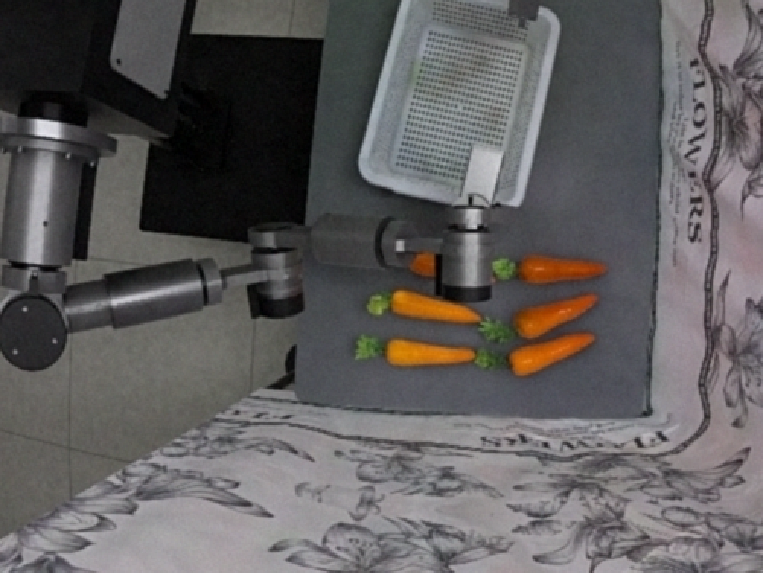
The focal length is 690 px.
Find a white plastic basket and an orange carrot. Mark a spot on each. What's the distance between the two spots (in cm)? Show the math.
White plastic basket: at (389, 177), depth ≈ 103.3 cm
Orange carrot: at (527, 364), depth ≈ 108.1 cm
Difference in the image plane ≈ 36.6 cm
Depth difference = 108.1 - 103.3 = 4.8 cm
Distance = sqrt(difference in the image plane^2 + depth difference^2) = sqrt(36.6^2 + 4.8^2) = 36.9 cm
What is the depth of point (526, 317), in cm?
108.6
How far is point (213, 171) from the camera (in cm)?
154.4
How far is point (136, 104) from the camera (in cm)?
66.3
